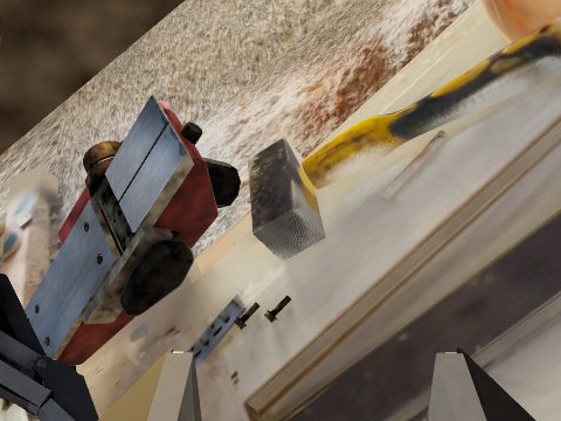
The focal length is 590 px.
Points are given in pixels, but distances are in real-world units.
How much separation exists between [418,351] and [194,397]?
258 mm

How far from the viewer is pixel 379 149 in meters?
0.472

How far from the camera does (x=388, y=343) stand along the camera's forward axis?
38.3 centimetres

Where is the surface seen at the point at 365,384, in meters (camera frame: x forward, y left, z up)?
(0.375, -0.054, -0.111)

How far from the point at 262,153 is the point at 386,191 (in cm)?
13.0

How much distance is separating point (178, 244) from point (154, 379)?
0.351 metres

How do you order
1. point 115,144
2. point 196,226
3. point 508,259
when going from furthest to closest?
point 115,144 > point 196,226 > point 508,259

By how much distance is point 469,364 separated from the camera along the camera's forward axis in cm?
12.9

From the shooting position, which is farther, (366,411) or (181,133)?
(181,133)

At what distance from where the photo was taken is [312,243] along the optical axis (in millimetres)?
486

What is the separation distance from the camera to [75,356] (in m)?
0.552

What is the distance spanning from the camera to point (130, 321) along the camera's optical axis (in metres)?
0.555

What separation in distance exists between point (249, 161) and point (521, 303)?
0.282m

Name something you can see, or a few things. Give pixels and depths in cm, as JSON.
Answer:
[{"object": "thin brownish stick", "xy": [442, 133], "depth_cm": 47.0}, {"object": "silvery metal plate", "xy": [226, 323], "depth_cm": 48.8}, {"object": "long flat bar", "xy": [387, 385], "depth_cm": 36.5}]

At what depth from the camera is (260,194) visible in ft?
1.643

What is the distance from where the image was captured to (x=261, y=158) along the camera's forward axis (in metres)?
0.536

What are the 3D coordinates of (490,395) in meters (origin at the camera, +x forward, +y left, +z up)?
(0.121, -0.044, -0.039)

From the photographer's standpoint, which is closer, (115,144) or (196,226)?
(196,226)
